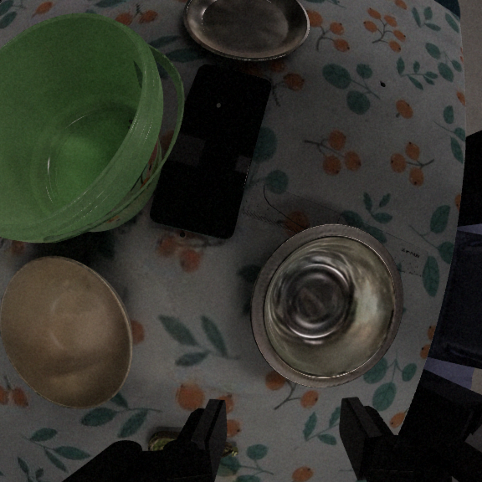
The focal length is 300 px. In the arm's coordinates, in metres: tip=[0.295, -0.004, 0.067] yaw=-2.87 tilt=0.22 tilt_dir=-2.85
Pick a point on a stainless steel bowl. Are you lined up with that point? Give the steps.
Stainless steel bowl: at (315, 309)
Spot straight below the gripper: (244, 341)
Gap right in the picture: about 0.066 m
Gap up in the picture: about 0.027 m
Picture right, in the arm's axes = (cos(yaw), sin(yaw)) = (cos(-2.87), sin(-2.87)) = (-0.963, -0.268)
Picture up, in the arm's axes = (-sin(yaw), cos(yaw)) = (0.268, -0.963)
Move = gap right * picture right + gap up * picture up = 0.066 * (-0.963, -0.268) + 0.027 * (0.268, -0.963) = (-0.056, -0.044) m
Target = tip + move = (0.295, -0.004) + (-0.056, -0.044) = (0.239, -0.048) m
Distance to move = sqrt((-0.056)^2 + (-0.044)^2) = 0.071 m
Lined up (within 0.02 m)? 0.071 >= 0.02, so no
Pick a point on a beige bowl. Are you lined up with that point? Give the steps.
Beige bowl: at (74, 304)
Spot straight below the gripper: (244, 341)
Gap right in the picture: about -0.153 m
Gap up in the picture: about 0.032 m
Picture right, in the arm's axes = (cos(yaw), sin(yaw)) = (cos(-2.87), sin(-2.87)) = (-0.963, -0.268)
Picture up, in the arm's axes = (-sin(yaw), cos(yaw)) = (0.268, -0.963)
Move = gap right * picture right + gap up * picture up = -0.153 * (-0.963, -0.268) + 0.032 * (0.268, -0.963) = (0.156, 0.010) m
Target = tip + move = (0.295, -0.004) + (0.156, 0.010) = (0.451, 0.006) m
Distance to move = sqrt(0.156^2 + 0.010^2) = 0.156 m
Lined up (within 0.02 m)? 0.156 >= 0.02, so no
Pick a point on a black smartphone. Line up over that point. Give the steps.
Black smartphone: at (194, 173)
Spot straight below the gripper: (244, 341)
Gap right in the picture: about -0.044 m
Gap up in the picture: about 0.145 m
Picture right, in the arm's axes = (cos(yaw), sin(yaw)) = (cos(-2.87), sin(-2.87)) = (-0.963, -0.268)
Picture up, in the arm's axes = (-sin(yaw), cos(yaw)) = (0.268, -0.963)
Move = gap right * picture right + gap up * picture up = -0.044 * (-0.963, -0.268) + 0.145 * (0.268, -0.963) = (0.081, -0.128) m
Target = tip + move = (0.295, -0.004) + (0.081, -0.128) = (0.376, -0.132) m
Distance to move = sqrt(0.081^2 + (-0.128)^2) = 0.151 m
Lined up to begin with (within 0.02 m)? 0.151 >= 0.02, so no
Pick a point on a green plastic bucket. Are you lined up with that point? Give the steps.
Green plastic bucket: at (64, 71)
Spot straight below the gripper: (244, 341)
Gap right in the picture: about -0.154 m
Gap up in the picture: about 0.216 m
Picture right, in the arm's axes = (cos(yaw), sin(yaw)) = (cos(-2.87), sin(-2.87)) = (-0.963, -0.268)
Picture up, in the arm's axes = (-sin(yaw), cos(yaw)) = (0.268, -0.963)
Move = gap right * picture right + gap up * picture up = -0.154 * (-0.963, -0.268) + 0.216 * (0.268, -0.963) = (0.206, -0.167) m
Target = tip + move = (0.295, -0.004) + (0.206, -0.167) = (0.501, -0.171) m
Distance to move = sqrt(0.206^2 + (-0.167)^2) = 0.265 m
Lined up (within 0.02 m)? 0.265 >= 0.02, so no
